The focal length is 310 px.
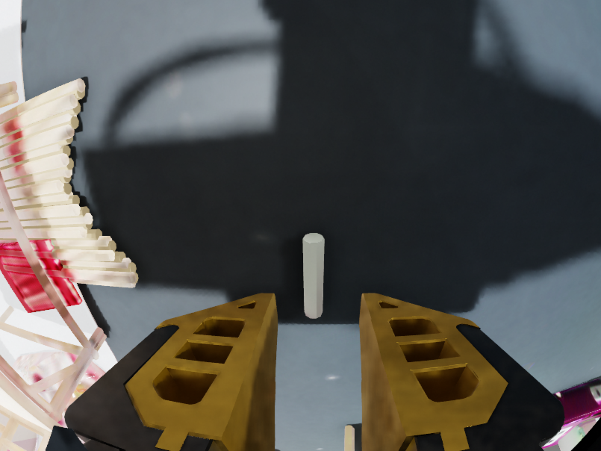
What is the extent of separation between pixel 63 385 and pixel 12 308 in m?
0.108

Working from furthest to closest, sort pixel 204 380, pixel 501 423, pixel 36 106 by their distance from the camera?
pixel 36 106, pixel 204 380, pixel 501 423

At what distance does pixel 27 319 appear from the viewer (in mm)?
157

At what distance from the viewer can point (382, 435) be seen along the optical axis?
47 millimetres

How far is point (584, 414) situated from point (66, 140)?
35.5cm

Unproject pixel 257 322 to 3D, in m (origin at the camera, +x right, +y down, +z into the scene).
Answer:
(-0.011, 0.023, 0.072)

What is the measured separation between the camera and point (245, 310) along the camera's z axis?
7.8cm

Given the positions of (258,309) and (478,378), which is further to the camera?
(258,309)

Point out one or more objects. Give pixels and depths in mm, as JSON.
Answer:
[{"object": "miniature wooden daybed", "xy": [89, 348], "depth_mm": 130}, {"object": "white stick", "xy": [317, 249], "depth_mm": 97}]

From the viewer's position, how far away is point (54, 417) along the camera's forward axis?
94 mm

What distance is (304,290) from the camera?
0.354 feet

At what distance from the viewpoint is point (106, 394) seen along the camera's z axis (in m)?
0.039

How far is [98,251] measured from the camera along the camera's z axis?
106mm

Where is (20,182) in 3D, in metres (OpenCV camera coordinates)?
(-0.122, -0.017, 0.095)

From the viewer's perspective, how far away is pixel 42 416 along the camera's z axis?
82 mm

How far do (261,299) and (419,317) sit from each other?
0.144 ft

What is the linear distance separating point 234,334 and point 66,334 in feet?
0.533
